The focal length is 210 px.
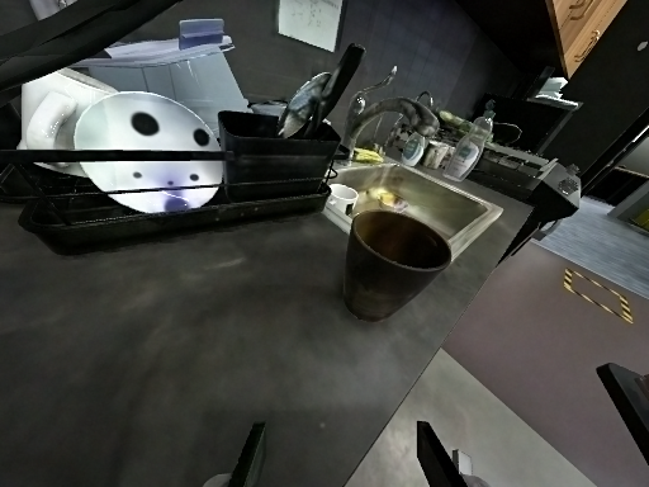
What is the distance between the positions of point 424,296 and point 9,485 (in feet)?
1.218

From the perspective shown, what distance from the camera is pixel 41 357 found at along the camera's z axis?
0.164m

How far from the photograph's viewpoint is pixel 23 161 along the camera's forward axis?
163 mm

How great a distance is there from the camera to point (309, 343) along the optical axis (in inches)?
8.39

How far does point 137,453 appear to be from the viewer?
0.136m

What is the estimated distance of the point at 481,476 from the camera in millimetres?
806

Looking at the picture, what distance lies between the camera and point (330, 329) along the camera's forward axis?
229mm

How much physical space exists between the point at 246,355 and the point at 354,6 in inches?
32.39

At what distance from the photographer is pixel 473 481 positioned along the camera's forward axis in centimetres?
9.0

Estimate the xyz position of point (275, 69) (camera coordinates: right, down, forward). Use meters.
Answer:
(-0.120, -0.430, 0.513)

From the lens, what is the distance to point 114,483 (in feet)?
0.412

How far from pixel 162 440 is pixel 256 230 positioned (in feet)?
0.817

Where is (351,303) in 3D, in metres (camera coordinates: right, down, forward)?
(0.031, 0.068, 0.235)

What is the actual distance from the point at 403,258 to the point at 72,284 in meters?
0.357

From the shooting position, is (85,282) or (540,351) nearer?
(85,282)

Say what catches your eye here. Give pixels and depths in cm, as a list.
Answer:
- cabinet door (567, 32): 85.2 cm
- black dish drying rack (57, 201): 26.1 cm
- dark brown mug (385, 266): 17.2 cm
- tap spout (427, 127): 40.0 cm

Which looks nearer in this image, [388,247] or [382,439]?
[388,247]

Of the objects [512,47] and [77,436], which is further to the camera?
[512,47]
